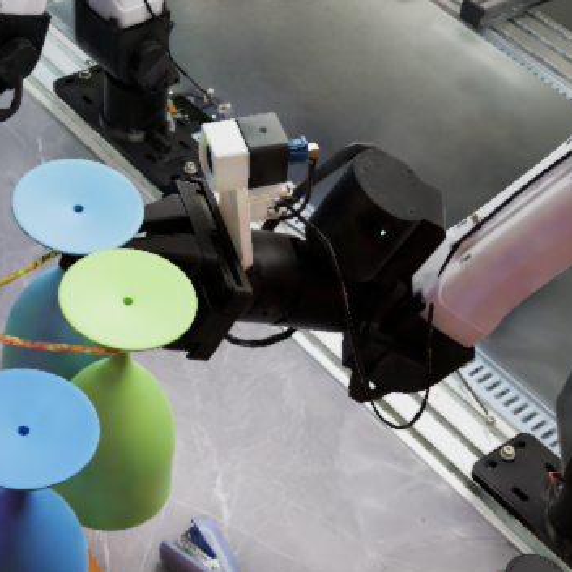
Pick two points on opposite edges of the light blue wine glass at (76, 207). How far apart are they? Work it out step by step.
Actual size ≈ 7.5 cm
Edge pixels: (11, 207), (143, 207)
Size in pixels = 143 − 11 = 132 px
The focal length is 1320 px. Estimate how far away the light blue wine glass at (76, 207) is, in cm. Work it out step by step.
Depth = focal length × actual size ÷ size in pixels = 1320 × 7.5 ÷ 132 = 75.0 cm
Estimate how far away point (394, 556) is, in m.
1.038
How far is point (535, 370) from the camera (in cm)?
118.6
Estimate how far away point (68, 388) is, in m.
0.666
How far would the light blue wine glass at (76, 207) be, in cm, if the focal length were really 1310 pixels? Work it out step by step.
Depth = focal length × actual size ÷ size in pixels = 1310 × 7.5 ÷ 132 = 74.4 cm
